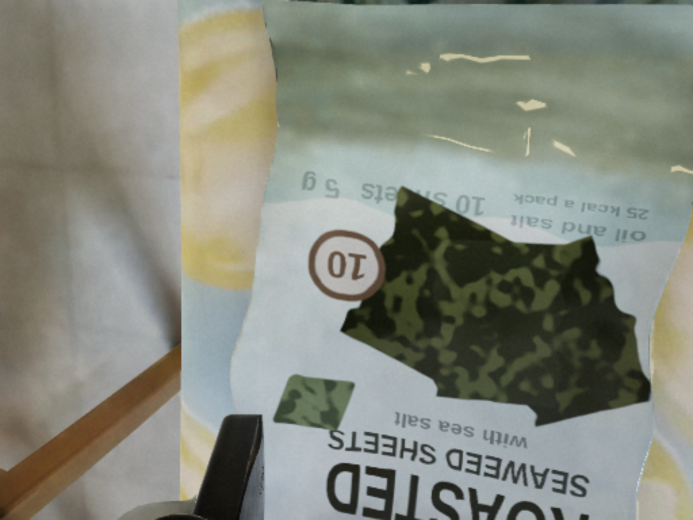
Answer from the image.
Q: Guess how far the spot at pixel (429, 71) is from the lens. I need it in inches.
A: Its depth is about 6.4 inches.
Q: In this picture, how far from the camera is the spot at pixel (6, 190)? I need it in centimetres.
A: I'd say 115.0 centimetres.
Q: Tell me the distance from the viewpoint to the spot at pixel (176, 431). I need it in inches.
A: It's about 45.8 inches away.
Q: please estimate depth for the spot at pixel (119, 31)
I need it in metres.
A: 1.040 metres, roughly.
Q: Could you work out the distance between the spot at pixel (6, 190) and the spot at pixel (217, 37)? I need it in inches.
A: Roughly 41.2 inches in a straight line.
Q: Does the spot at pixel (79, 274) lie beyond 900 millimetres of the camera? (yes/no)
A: yes
